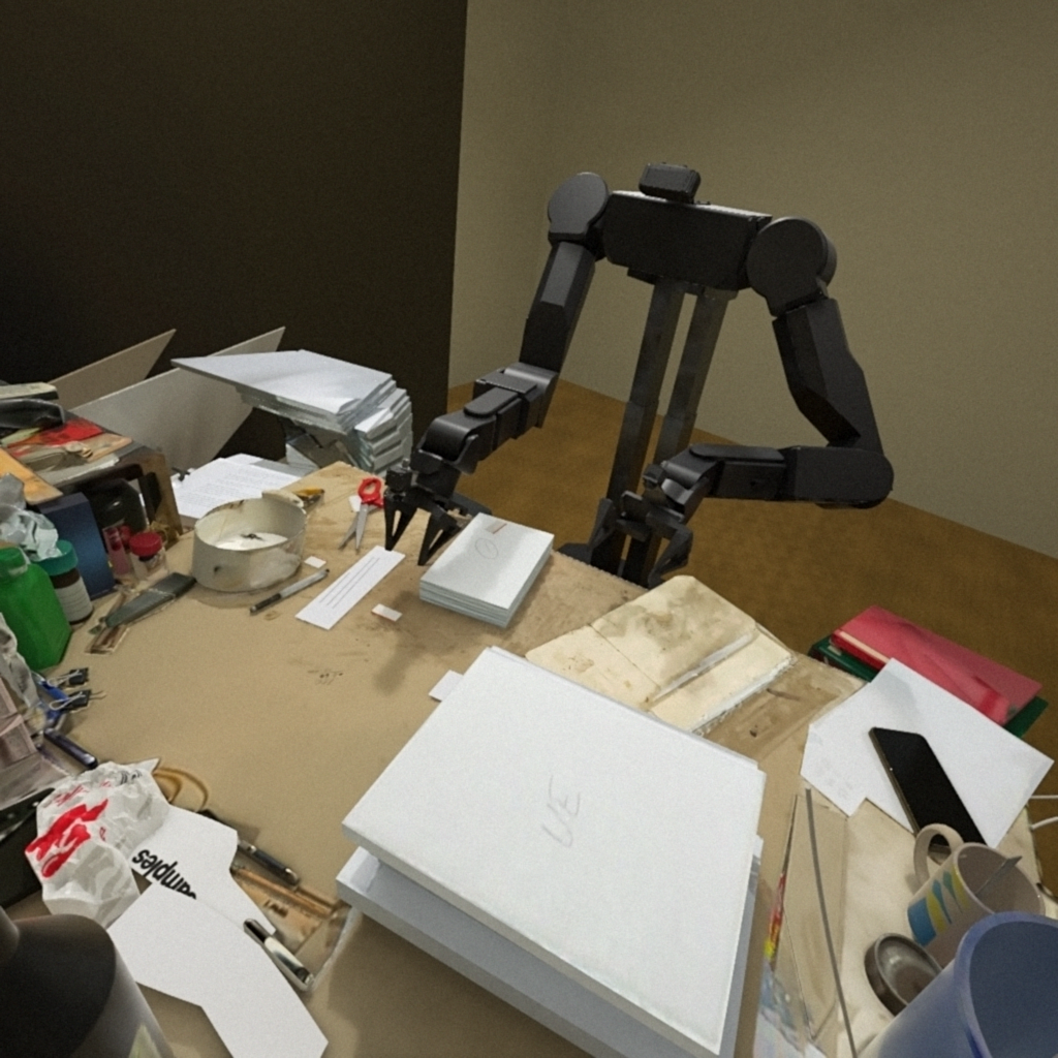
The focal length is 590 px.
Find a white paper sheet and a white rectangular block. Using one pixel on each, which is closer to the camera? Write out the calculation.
White paper sheet: at (992, 770), depth ≈ 74.6 cm
White rectangular block: at (500, 809), depth ≈ 45.0 cm
Compare the depths: 45.0 < 74.6
Closer to the camera: white rectangular block
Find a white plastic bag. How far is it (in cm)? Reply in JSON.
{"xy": [103, 833], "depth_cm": 50.8}
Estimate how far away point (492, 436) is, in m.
0.894
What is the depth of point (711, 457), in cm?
92.2
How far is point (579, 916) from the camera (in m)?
0.393
